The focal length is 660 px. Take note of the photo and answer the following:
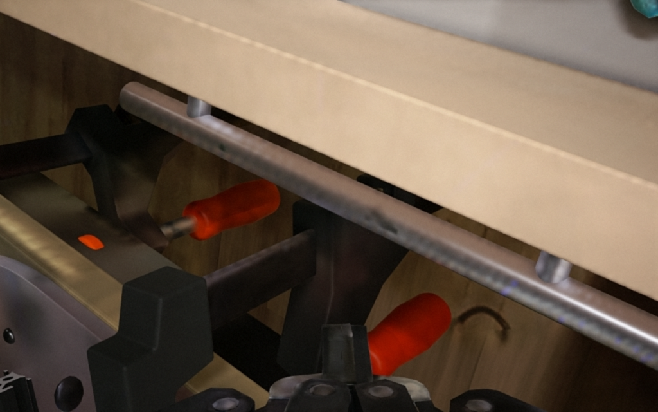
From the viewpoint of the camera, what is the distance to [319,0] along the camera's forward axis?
0.741 ft

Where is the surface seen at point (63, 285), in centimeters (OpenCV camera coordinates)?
(-9.8, 2.9, 24.3)

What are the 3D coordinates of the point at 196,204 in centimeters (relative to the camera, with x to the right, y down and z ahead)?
(-7.4, -0.1, 36.9)

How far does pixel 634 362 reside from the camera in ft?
3.10

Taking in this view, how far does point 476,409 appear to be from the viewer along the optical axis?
122 mm

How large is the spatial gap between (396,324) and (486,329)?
813 mm

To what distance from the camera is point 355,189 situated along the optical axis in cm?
19.7

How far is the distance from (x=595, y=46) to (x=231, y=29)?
0.350ft

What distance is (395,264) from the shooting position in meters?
0.29

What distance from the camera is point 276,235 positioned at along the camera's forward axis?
4.319 feet

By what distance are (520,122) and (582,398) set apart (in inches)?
39.48

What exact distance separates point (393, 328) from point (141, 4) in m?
0.20

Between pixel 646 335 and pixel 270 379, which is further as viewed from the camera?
pixel 270 379

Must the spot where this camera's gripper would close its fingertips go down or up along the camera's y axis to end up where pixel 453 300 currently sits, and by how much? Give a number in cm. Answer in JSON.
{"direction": "down", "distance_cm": 11.7}

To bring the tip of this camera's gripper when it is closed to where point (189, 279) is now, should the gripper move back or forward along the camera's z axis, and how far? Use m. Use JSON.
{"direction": "forward", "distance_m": 0.022}

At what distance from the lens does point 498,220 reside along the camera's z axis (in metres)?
0.12

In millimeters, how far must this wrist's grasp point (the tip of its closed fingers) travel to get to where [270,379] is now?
86

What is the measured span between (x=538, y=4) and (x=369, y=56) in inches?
2.88

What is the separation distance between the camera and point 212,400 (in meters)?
0.13

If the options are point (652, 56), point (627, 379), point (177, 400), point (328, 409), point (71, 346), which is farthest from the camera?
point (627, 379)

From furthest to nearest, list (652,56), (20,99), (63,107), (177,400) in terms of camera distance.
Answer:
(20,99), (63,107), (177,400), (652,56)

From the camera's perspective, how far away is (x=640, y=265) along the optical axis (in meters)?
0.10

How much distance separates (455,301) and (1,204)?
90.5 cm

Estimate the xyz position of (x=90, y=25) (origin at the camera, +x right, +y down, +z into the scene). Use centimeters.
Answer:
(-6.3, -4.8, 17.4)

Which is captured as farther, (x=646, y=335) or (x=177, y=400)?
(x=177, y=400)

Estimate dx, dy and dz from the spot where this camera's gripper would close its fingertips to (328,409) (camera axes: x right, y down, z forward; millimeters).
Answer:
(-4, -3, -54)

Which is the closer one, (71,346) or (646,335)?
(646,335)
